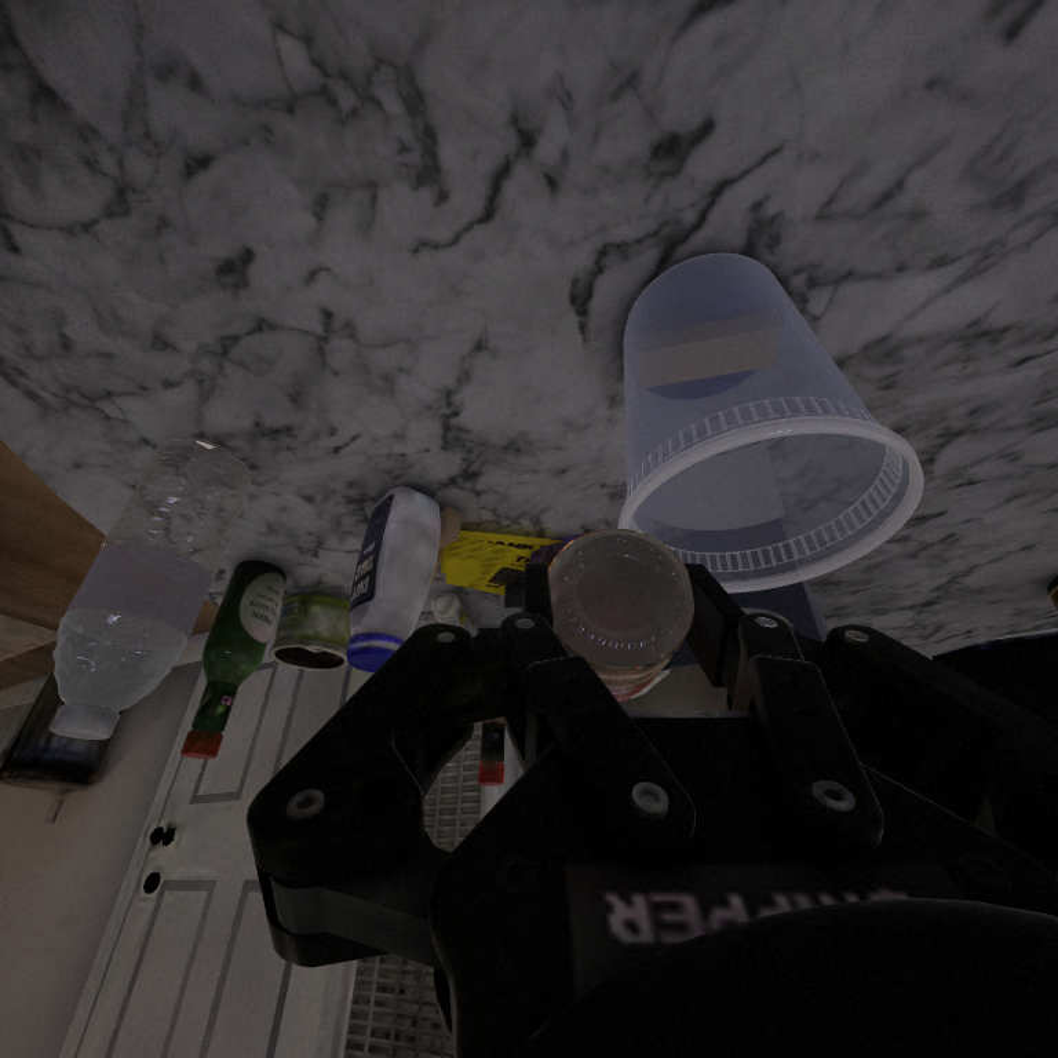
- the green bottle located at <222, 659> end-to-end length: 15.4 cm
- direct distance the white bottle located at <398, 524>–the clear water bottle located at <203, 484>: 13.1 cm
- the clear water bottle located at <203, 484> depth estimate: 35.1 cm
